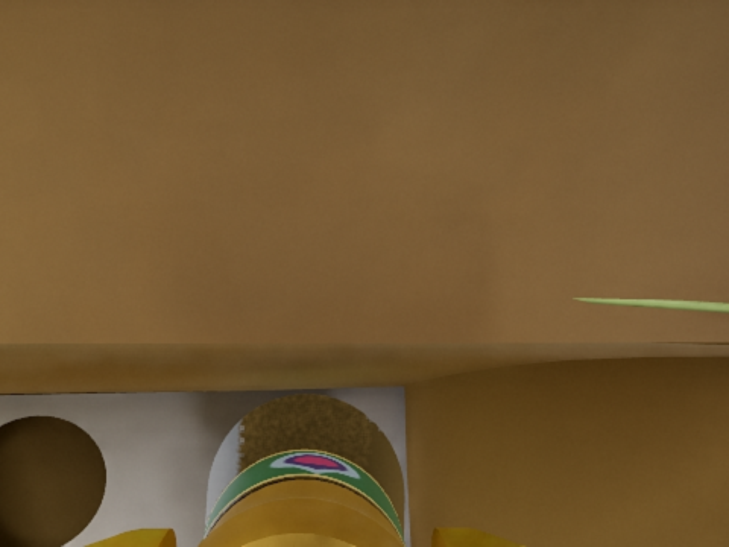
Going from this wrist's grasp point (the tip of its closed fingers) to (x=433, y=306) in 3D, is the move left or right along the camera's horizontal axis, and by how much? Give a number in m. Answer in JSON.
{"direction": "right", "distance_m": 0.018}

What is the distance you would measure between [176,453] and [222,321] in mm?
251

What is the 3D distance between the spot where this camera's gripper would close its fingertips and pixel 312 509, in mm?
13

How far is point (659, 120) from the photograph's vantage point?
0.257ft

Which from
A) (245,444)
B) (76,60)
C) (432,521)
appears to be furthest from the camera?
(432,521)

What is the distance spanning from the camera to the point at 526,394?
0.25m

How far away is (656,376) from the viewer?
0.19 m

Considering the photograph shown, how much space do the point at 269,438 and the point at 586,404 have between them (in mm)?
112

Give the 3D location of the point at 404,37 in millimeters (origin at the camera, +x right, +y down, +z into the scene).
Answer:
(4, -22, 65)

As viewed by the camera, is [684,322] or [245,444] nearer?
[684,322]

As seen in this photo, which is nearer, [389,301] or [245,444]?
[389,301]

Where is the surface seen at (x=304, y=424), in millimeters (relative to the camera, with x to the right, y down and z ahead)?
(-15, 36, 164)

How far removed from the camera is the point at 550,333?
10.0 cm

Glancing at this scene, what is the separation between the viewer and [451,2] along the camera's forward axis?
0.06 meters

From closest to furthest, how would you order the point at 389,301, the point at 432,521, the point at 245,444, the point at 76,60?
the point at 76,60 < the point at 389,301 < the point at 245,444 < the point at 432,521

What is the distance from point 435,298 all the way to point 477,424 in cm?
20.3

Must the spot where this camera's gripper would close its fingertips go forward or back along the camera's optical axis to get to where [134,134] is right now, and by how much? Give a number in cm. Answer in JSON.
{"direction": "back", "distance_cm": 2.6}

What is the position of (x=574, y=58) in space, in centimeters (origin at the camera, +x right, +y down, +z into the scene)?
(2.1, -2.2, 7.1)

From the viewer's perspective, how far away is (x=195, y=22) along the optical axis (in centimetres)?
5.9

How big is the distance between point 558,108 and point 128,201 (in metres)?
0.05

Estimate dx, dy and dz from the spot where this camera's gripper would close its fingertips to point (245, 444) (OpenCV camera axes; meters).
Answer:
(-0.020, 0.003, 0.073)

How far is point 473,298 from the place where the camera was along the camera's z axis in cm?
9.1

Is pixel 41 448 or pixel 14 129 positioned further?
pixel 41 448

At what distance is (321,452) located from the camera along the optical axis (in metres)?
0.13

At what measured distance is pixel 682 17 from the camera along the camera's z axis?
0.231 ft

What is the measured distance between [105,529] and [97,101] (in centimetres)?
28.4
